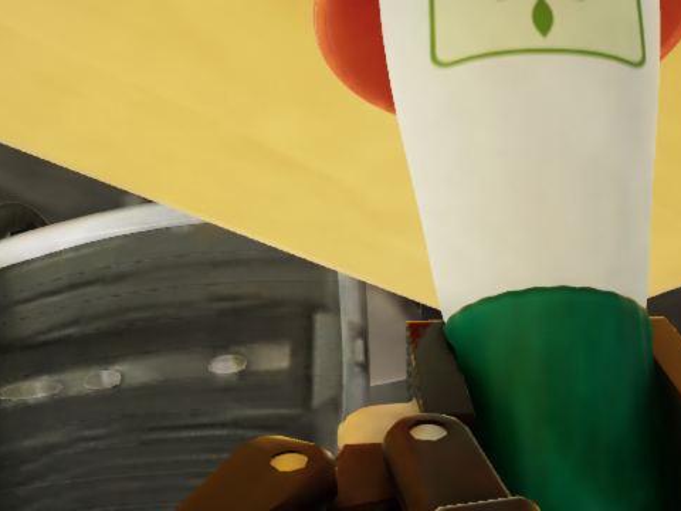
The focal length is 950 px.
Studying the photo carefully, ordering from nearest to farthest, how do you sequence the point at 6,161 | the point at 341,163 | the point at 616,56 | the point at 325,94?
1. the point at 616,56
2. the point at 325,94
3. the point at 341,163
4. the point at 6,161

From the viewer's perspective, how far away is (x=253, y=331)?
969 millimetres

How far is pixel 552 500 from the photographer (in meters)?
0.133

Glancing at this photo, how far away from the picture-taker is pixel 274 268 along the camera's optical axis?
0.987 m

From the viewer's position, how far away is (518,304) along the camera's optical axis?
146 mm

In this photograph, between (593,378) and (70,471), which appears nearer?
(593,378)

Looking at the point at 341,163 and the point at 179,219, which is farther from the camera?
the point at 179,219

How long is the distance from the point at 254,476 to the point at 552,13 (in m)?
0.096

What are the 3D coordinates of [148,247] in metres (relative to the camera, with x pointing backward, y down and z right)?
(-1.010, -0.008, -0.205)

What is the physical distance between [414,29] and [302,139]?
0.211m

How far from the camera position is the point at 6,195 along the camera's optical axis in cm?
186.0

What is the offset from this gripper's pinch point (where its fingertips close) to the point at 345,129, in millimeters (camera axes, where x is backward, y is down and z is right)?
(-205, -70, -32)

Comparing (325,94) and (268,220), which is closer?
(325,94)

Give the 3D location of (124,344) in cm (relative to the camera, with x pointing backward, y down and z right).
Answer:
(-98.7, 9.2, -22.5)

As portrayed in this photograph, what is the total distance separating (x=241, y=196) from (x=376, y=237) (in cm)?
7.4

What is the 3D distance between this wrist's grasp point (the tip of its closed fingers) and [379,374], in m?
1.176

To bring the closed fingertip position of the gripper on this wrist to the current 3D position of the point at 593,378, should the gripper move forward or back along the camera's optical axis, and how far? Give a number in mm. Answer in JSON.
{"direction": "back", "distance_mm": 30}

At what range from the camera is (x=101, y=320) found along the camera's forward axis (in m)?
1.003

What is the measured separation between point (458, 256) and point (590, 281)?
0.022 meters

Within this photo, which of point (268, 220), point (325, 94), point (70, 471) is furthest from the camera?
point (70, 471)

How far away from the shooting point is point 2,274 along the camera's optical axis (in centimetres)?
108.2

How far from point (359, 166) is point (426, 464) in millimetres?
292

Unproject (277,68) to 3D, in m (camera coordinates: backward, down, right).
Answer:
(-0.340, -0.067, -0.023)

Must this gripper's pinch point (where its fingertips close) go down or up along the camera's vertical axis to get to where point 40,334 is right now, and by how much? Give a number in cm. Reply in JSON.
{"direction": "down", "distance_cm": 6.5}

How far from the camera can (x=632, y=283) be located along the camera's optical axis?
0.151 m

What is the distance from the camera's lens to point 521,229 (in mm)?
151
